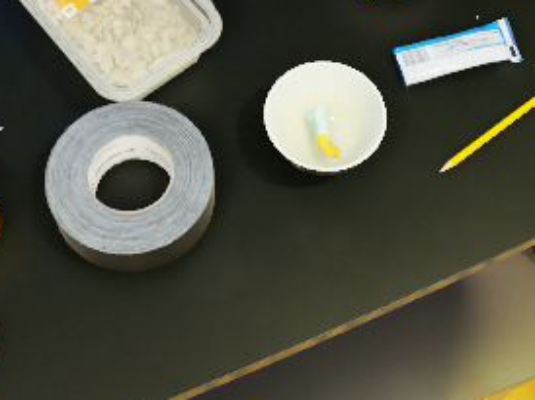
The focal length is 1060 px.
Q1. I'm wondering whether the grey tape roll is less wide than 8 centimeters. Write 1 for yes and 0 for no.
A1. 0

